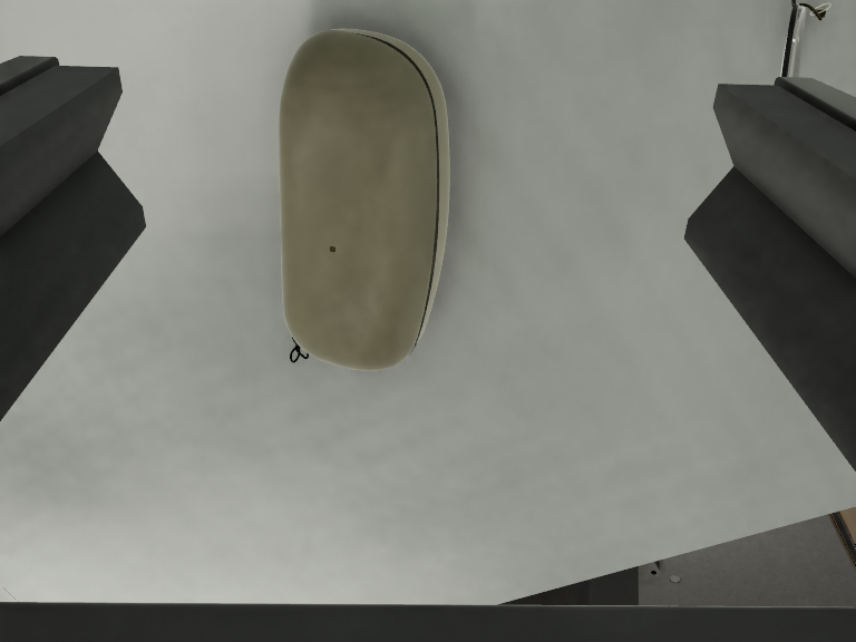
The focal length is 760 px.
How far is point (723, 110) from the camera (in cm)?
9.2
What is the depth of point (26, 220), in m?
0.079
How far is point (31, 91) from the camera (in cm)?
8.1
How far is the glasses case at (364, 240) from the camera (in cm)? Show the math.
Actual size ≈ 15.6 cm
Edge pixels: (364, 30), (364, 371)
Size in pixels = 371 - 30 = 341 px
Distance from the camera = focal length · actual size / size in pixels = 760 · 15.6 / 341 = 34.8 cm
